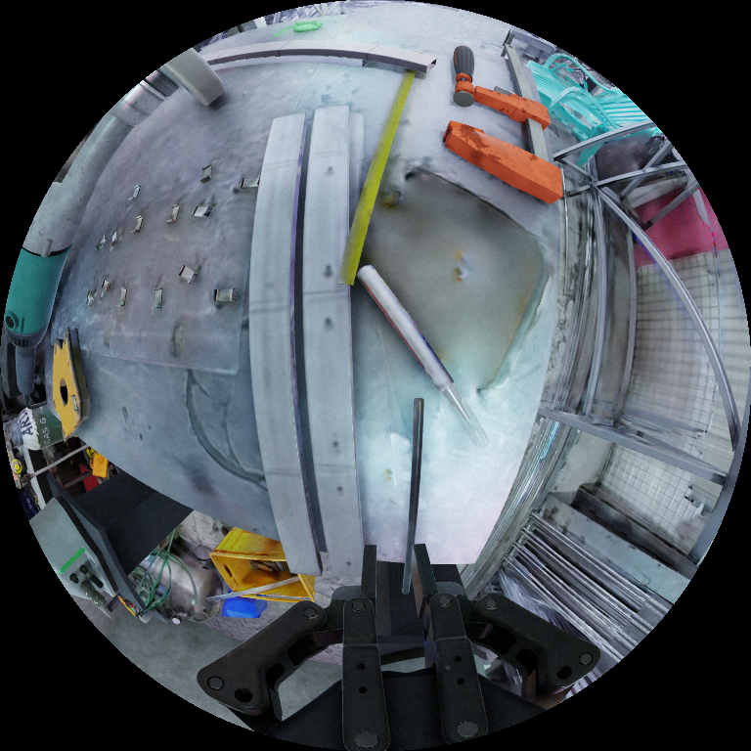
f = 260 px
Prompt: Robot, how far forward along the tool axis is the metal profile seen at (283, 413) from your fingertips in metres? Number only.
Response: 0.031

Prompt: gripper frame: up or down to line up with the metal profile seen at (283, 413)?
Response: up

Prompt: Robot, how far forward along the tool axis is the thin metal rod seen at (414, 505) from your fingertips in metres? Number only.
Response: 0.036

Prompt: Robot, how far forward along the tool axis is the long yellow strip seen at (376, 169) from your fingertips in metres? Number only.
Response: 0.027

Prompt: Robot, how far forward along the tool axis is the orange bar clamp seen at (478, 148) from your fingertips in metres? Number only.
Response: 0.017

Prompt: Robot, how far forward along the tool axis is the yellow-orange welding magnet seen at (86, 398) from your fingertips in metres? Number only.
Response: 0.034

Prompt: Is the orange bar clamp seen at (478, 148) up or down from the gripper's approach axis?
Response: up

